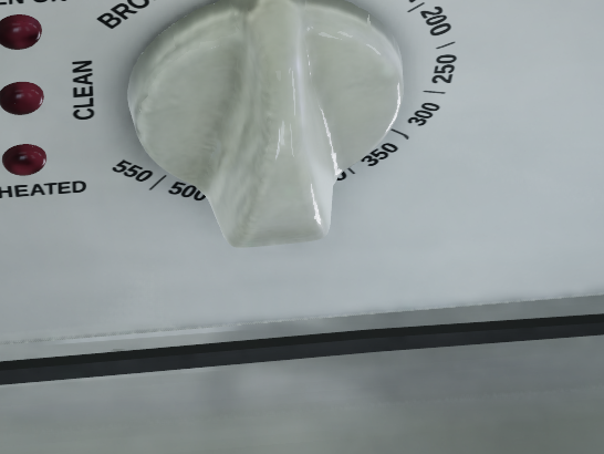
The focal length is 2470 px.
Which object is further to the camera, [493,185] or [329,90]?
[493,185]

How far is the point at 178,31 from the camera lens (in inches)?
16.78

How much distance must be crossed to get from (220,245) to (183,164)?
4.0 cm

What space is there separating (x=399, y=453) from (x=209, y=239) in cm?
17.3

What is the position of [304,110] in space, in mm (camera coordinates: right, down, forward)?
(0, -20, 425)

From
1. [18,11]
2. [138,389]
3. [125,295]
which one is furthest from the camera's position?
[138,389]

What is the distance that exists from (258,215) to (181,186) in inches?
1.52

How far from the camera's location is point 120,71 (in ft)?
1.437

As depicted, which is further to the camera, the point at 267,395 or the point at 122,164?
the point at 267,395

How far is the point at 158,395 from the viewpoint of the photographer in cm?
63.7

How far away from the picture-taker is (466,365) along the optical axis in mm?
647

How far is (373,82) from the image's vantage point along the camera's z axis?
1.430ft

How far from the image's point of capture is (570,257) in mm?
504

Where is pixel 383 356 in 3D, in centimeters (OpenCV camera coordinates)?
(2.1, 3.4, 64.4)

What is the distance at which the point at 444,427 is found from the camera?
2.113ft

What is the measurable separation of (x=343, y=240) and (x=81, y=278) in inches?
2.06

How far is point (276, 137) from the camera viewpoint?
0.419 meters
